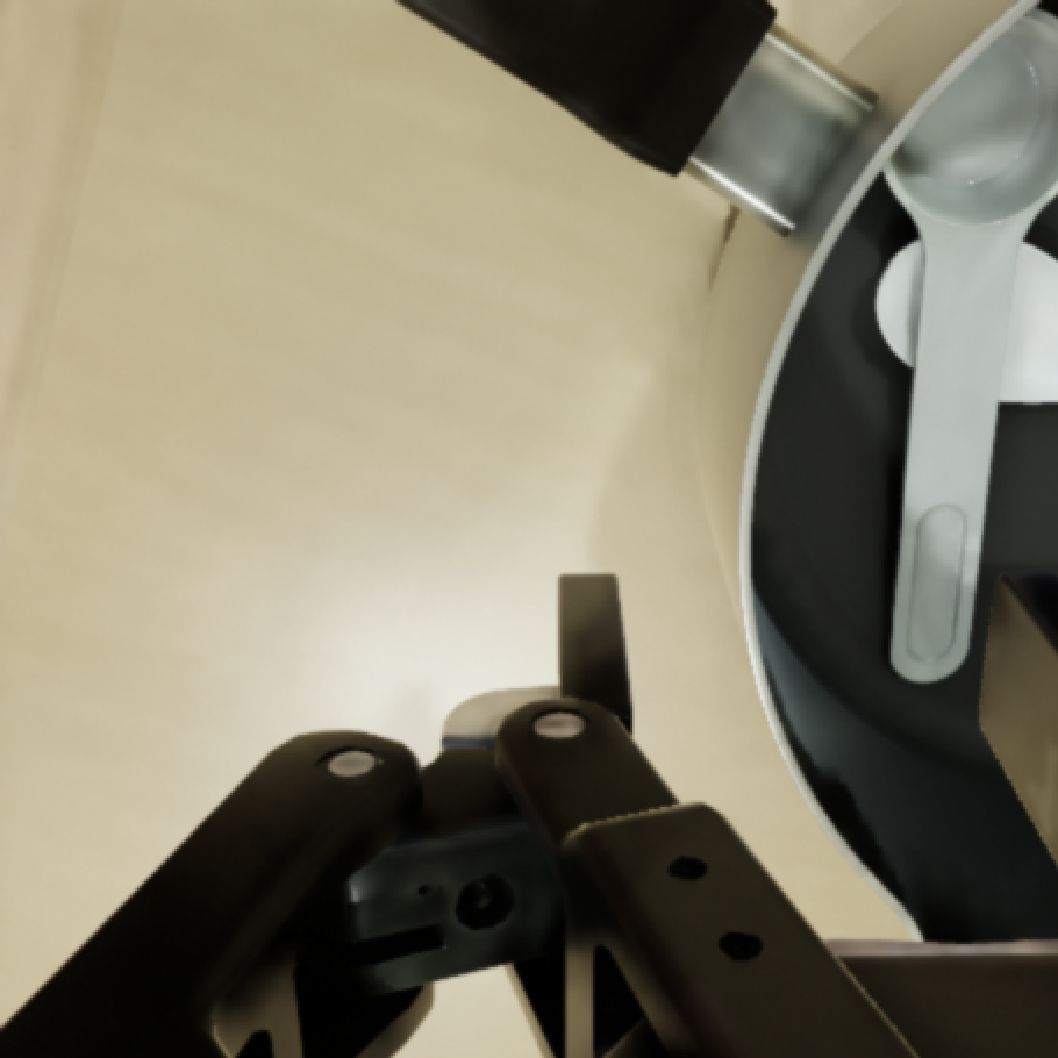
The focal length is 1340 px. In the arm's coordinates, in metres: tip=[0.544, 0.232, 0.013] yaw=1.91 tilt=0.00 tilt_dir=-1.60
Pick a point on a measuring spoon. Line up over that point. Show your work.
Measuring spoon: at (949, 159)
Spot straight below the gripper: (733, 461)
Error right in the picture ≈ 0.048 m
Error up in the picture ≈ 0.047 m
Picture right, in the arm's axes = (cos(yaw), sin(yaw)) = (cos(1.91), sin(1.91)) = (-0.333, 0.943)
Picture up, in the arm's axes = (-sin(yaw), cos(yaw)) = (-0.943, -0.333)
Move = error right * picture right + error up * picture up = 0.048 * (-0.333, 0.943) + 0.047 * (-0.943, -0.333) = (-0.060, 0.030) m
Target = tip + move = (0.544, 0.232) + (-0.060, 0.030) = (0.484, 0.262) m
Distance to move = sqrt((-0.060)^2 + 0.030^2) = 0.067 m
Already lined up (within 0.02 m)? 0.067 >= 0.02, so no
